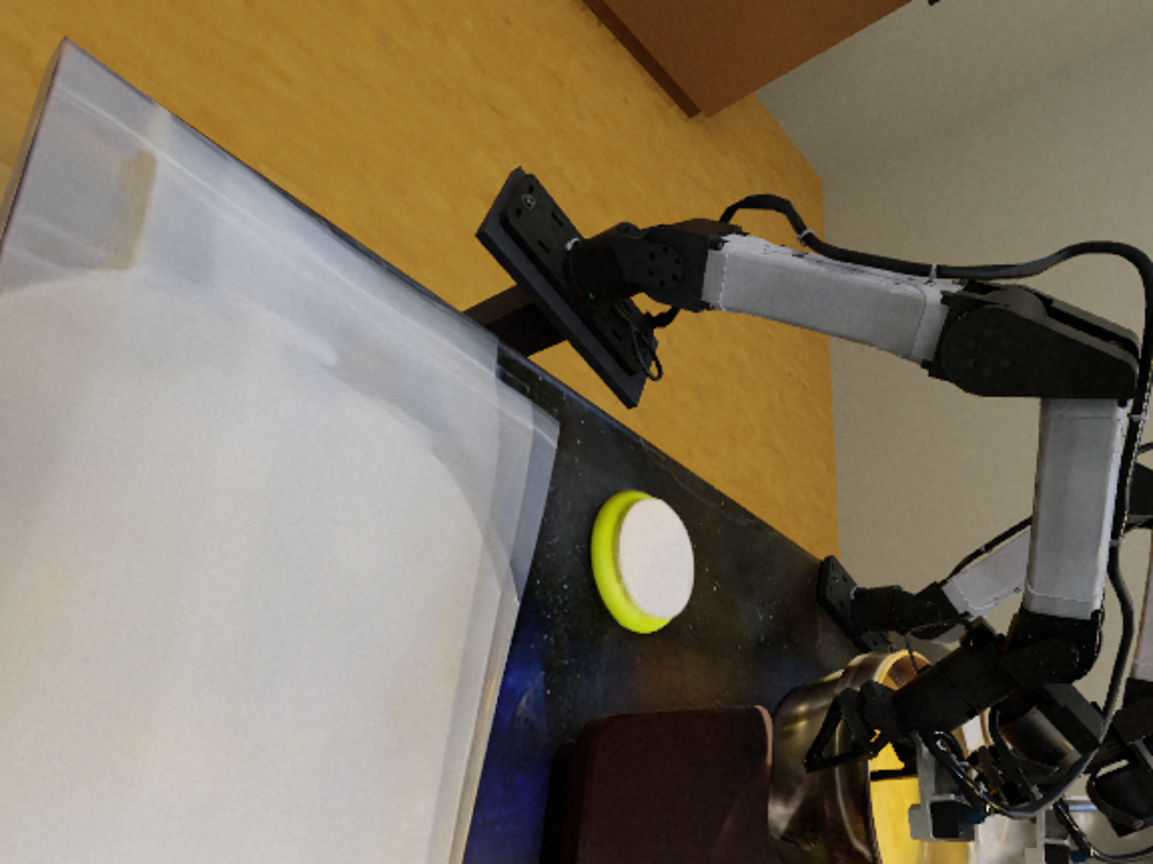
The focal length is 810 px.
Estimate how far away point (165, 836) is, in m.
0.39
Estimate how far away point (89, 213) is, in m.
0.41
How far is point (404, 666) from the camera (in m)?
0.53
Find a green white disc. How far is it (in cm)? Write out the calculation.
Pixel: (626, 540)
Endpoints: (640, 491), (640, 632)
Size in the image = 632 − 491 = 141 px
Physical size ≈ 13.4 cm
Distance = focal length × physical size ÷ size in the image = 810 × 13.4 ÷ 141 = 77.0 cm
